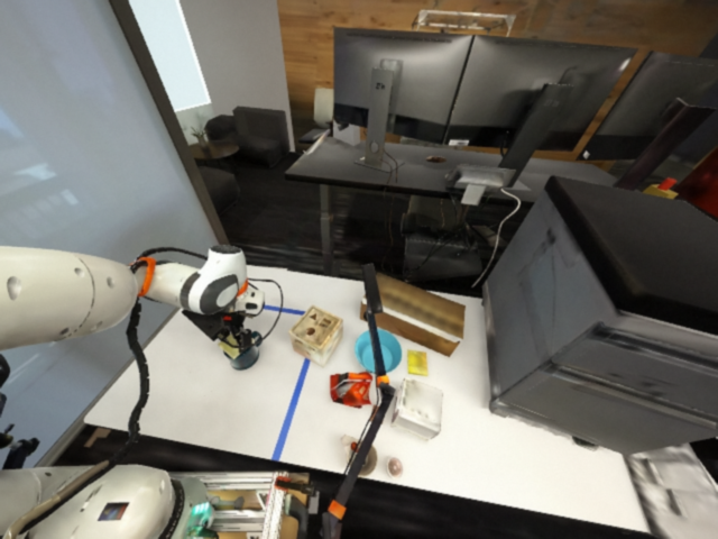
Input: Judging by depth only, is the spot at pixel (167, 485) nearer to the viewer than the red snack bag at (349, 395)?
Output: Yes.
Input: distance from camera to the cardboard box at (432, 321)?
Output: About 88 cm.
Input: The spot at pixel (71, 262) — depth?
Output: About 27 cm.
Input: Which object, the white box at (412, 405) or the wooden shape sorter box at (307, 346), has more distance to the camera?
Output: The wooden shape sorter box.
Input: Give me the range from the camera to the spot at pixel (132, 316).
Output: About 39 cm.
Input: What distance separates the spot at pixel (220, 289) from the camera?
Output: About 51 cm.
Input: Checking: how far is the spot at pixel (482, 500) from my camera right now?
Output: About 63 cm.
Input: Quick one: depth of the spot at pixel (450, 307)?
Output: About 96 cm.
